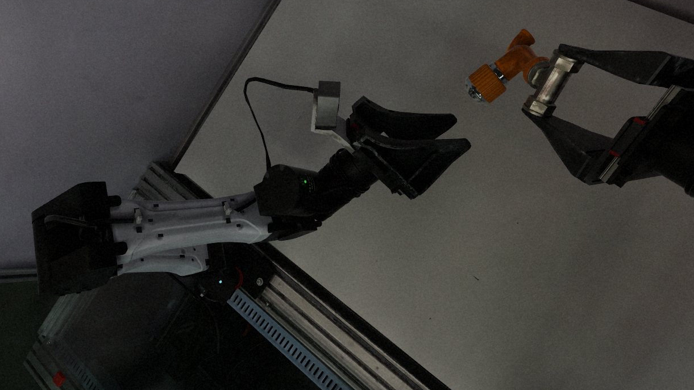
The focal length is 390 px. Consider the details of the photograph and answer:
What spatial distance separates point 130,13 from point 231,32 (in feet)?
0.78

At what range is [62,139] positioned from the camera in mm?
704

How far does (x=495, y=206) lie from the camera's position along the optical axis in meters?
0.67

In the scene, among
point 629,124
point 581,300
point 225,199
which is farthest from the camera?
point 581,300

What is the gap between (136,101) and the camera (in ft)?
2.56

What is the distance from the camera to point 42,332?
91.9 cm

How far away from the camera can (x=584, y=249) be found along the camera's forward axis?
62.2cm

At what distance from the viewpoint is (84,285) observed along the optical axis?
1.379 feet

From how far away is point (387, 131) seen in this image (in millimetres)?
495

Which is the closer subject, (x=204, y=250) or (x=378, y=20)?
(x=204, y=250)

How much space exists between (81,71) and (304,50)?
0.41 m

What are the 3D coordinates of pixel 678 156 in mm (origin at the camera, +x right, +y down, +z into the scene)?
(239, -27, 284)

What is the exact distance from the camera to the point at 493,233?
26.17 inches

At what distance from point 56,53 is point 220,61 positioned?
0.34 meters

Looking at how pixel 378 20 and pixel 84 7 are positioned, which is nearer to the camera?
pixel 84 7

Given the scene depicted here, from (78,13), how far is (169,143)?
342 millimetres

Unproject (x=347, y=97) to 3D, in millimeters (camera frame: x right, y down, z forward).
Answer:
(1, -196, 780)
